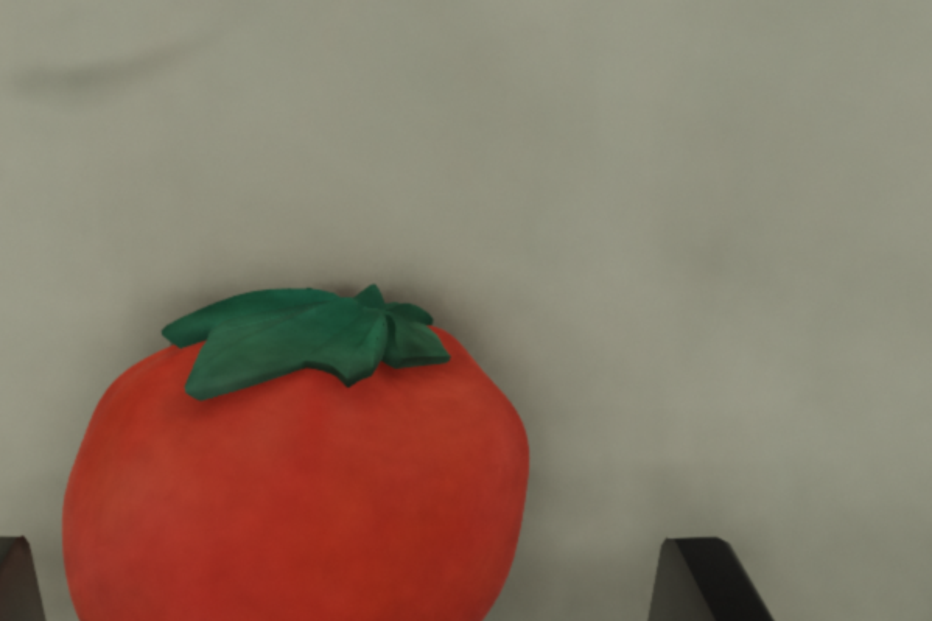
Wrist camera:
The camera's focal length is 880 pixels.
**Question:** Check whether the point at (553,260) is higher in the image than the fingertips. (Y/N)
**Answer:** Y

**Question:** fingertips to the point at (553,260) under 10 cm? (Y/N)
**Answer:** Y

